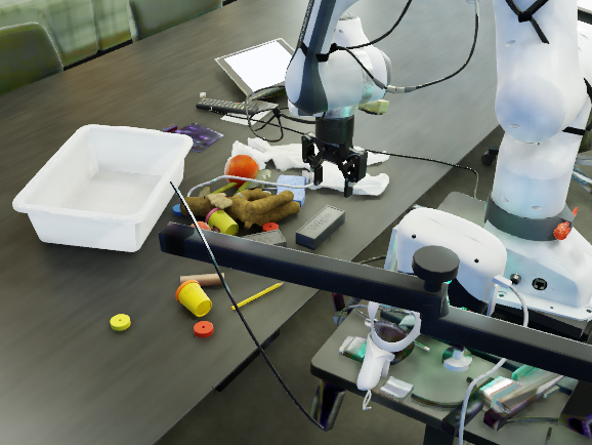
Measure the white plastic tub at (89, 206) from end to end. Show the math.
Physical span ≈ 28.4 cm
Edge pixels: (33, 178), (172, 194)
Span in the image = √((172 − 33)² + (194 − 178)²) = 140 px
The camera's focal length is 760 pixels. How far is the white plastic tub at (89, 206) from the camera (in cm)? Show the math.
Distance from the camera = focal length × physical span / span in the image = 760 × 28.4 / 140 = 154.2 cm
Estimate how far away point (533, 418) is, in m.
1.048
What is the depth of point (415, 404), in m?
1.073
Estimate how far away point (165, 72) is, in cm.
226.1
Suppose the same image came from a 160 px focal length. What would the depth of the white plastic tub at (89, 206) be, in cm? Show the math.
Distance from the camera = focal length × physical span / span in the image = 160 × 28.4 / 140 = 32.5 cm
